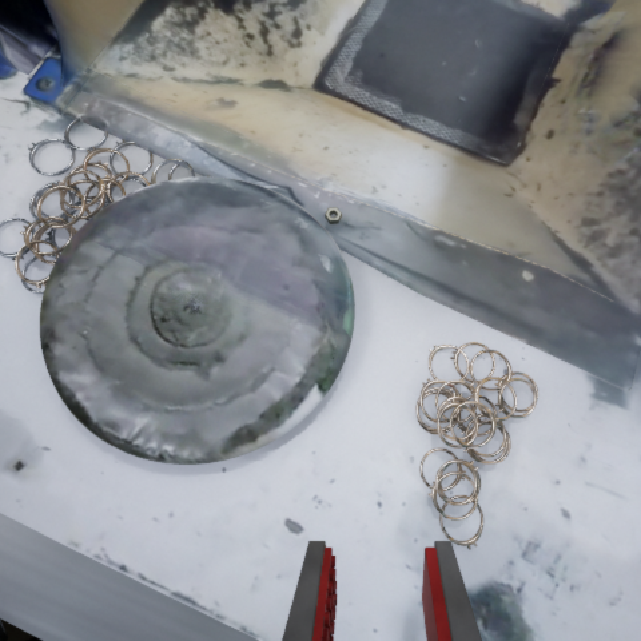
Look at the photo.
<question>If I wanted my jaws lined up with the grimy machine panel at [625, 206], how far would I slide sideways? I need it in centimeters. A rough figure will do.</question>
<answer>14 centimeters to the right.</answer>
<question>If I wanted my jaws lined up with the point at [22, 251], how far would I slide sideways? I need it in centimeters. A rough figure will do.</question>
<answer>16 centimeters to the left.</answer>
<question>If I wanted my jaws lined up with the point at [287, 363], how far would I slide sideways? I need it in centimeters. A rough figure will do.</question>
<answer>4 centimeters to the left.</answer>
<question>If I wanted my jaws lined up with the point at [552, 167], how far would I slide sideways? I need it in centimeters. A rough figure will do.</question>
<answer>11 centimeters to the right.</answer>
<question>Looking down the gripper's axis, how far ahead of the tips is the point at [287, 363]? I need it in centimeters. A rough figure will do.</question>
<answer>Approx. 6 centimeters.</answer>
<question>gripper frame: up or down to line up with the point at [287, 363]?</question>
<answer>Up.</answer>
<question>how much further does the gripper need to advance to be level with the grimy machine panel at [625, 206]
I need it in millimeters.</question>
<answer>Approx. 152 millimeters.</answer>
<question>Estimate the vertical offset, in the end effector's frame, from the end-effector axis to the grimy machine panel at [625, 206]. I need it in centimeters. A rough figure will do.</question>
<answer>10 centimeters up.</answer>
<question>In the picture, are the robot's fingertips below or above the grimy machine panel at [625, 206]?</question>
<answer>Below.</answer>
